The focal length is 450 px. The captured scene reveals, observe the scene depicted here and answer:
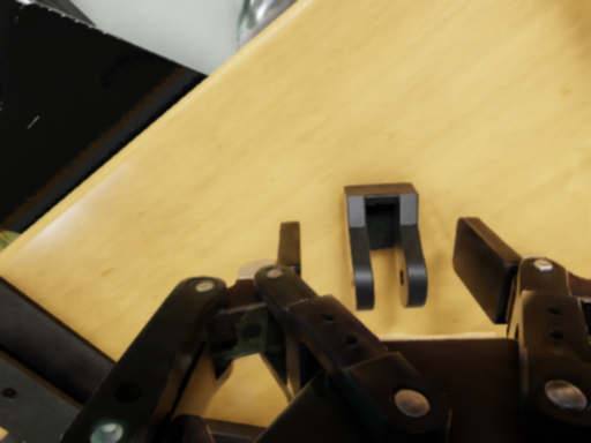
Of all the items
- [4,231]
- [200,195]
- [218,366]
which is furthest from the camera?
[4,231]

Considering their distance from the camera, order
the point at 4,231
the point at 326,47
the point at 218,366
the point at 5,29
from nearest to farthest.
the point at 218,366, the point at 326,47, the point at 5,29, the point at 4,231

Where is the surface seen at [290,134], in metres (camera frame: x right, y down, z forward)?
(-0.002, -0.035, 0.179)

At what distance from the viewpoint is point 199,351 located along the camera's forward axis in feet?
0.34

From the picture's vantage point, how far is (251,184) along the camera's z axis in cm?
18.6

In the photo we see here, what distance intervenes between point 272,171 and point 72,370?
0.14m

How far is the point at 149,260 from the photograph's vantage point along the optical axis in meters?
0.20

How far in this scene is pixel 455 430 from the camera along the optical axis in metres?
0.07

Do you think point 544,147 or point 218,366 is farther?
point 544,147

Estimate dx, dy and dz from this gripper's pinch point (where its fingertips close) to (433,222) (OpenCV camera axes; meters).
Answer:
(0.029, -0.006, 0.021)

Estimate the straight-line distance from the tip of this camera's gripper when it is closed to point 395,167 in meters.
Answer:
0.03

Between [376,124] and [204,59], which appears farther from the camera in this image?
[204,59]

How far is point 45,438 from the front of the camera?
0.627 feet

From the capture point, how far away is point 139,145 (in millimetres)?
180

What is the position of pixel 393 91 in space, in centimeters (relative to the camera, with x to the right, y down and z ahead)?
(3.7, -5.0, 17.3)

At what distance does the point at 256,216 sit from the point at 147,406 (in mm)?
118

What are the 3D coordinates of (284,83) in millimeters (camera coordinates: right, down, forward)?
(-4, -53, 172)

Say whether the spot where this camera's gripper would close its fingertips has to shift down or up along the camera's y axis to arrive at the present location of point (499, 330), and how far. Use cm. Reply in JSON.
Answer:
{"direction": "down", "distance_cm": 4.5}

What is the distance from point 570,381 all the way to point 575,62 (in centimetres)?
14.1

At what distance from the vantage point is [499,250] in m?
0.14

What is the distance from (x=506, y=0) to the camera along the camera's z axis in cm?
16.2

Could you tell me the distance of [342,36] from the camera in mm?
166

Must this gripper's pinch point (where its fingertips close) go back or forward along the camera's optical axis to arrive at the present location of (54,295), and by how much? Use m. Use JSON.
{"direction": "forward", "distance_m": 0.033}

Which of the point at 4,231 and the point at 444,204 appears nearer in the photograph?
the point at 444,204

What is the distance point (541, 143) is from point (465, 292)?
0.07 m

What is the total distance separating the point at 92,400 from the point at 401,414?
5.3cm
